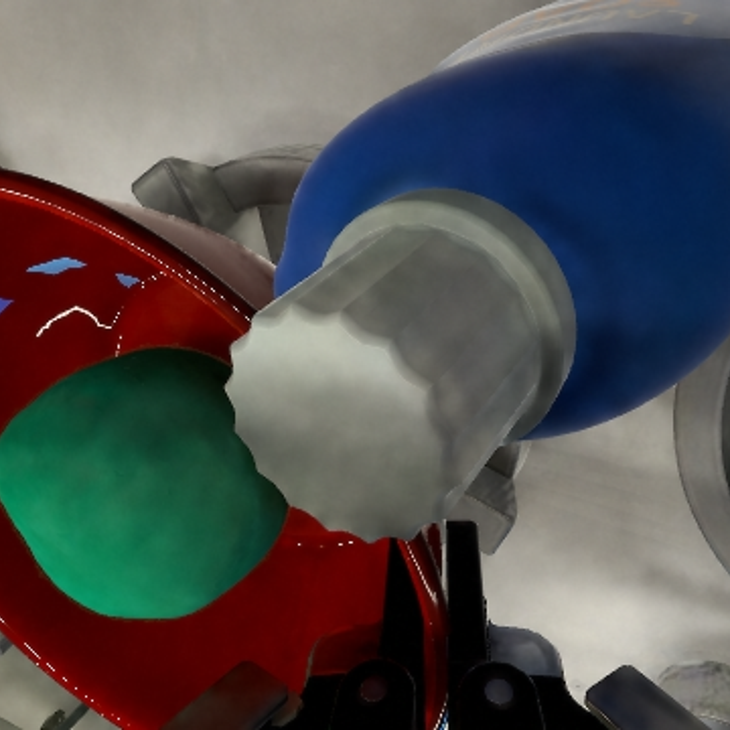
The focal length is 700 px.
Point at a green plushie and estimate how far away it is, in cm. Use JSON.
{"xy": [149, 497], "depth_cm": 13.9}
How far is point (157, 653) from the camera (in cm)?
20.2
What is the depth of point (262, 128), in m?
0.191
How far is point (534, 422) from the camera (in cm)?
6.3
